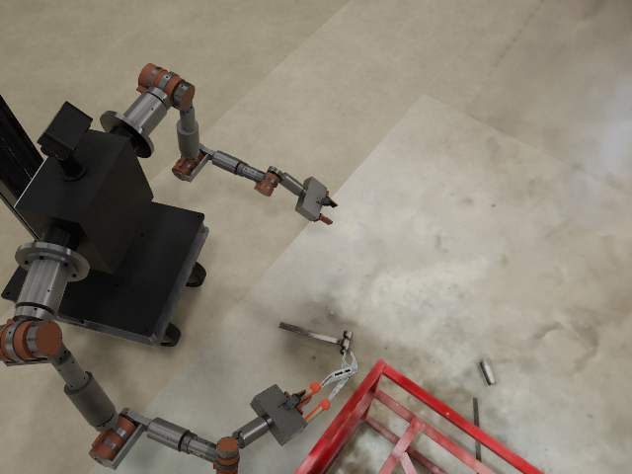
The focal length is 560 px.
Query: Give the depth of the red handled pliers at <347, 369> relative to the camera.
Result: approximately 5.4 ft
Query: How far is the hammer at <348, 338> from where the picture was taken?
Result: approximately 6.8 ft
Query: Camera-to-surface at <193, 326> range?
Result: approximately 7.0 ft
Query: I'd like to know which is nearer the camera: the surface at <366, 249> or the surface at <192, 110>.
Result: the surface at <192, 110>
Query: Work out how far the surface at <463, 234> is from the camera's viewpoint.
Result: approximately 7.7 ft
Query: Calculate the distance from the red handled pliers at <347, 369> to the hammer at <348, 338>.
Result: approximately 1.5 ft
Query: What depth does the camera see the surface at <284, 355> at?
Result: approximately 6.8 ft
